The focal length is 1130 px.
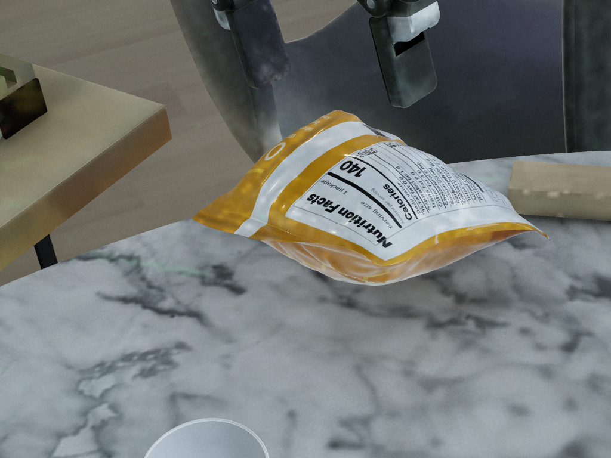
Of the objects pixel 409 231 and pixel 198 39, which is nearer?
pixel 409 231

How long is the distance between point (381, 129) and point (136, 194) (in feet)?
2.69

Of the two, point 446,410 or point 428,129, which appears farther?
point 428,129

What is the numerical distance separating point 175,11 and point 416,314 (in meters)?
0.57

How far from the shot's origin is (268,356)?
1.627 feet

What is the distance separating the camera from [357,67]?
1263 millimetres

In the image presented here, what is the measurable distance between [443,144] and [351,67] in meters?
0.18

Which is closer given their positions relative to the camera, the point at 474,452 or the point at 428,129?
the point at 474,452

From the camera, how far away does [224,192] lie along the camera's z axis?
1.89 meters

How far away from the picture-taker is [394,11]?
16.38 inches

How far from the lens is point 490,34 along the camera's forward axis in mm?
1264

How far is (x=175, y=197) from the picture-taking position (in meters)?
1.89

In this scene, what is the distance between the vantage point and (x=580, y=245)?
1.752ft

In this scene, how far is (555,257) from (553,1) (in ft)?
2.73

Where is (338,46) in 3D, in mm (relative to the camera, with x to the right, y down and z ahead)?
(38, -209, 1291)

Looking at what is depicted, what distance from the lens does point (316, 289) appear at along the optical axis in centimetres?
52.8

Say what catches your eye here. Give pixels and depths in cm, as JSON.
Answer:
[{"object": "snack packet", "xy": [377, 206], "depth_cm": 45.4}]

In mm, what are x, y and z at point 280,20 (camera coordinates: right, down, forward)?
(-53, -436, 2355)
